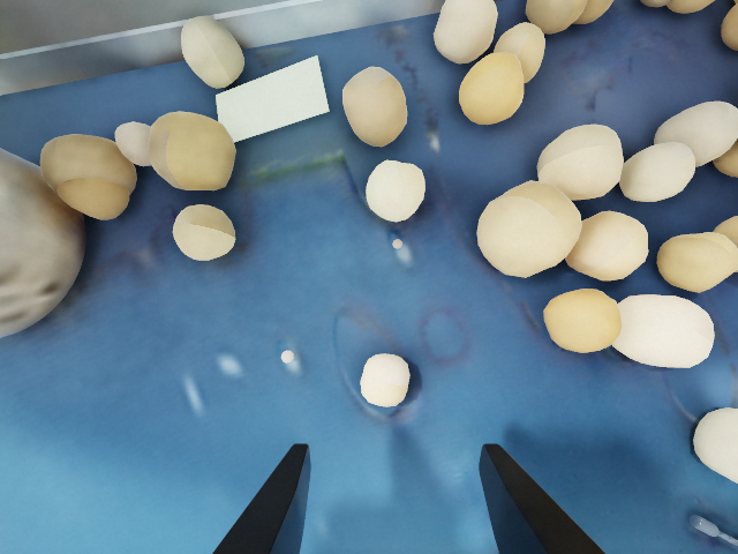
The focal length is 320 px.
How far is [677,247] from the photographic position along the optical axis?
5.45 inches

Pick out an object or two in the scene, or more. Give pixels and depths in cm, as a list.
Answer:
- pale paper slip (276,104): 16.1 cm

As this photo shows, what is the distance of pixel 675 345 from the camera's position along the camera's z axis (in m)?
0.120

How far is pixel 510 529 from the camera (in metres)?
0.069

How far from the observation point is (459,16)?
0.147m

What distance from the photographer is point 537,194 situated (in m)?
0.123

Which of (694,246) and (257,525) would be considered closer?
(257,525)

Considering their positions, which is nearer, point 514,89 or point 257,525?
point 257,525

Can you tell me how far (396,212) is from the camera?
0.138m

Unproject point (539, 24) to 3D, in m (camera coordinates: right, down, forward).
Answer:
(0.086, -0.127, 0.160)

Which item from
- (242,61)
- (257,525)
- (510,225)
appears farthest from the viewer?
(242,61)

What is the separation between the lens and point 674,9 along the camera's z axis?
0.547ft

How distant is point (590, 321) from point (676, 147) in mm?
89

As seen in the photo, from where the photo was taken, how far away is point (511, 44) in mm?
145

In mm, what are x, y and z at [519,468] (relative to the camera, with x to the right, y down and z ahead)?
(36, 45, 75)

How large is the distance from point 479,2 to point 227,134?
0.128 meters

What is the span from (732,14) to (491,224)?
0.571 feet

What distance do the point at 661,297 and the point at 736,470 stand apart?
0.233 feet
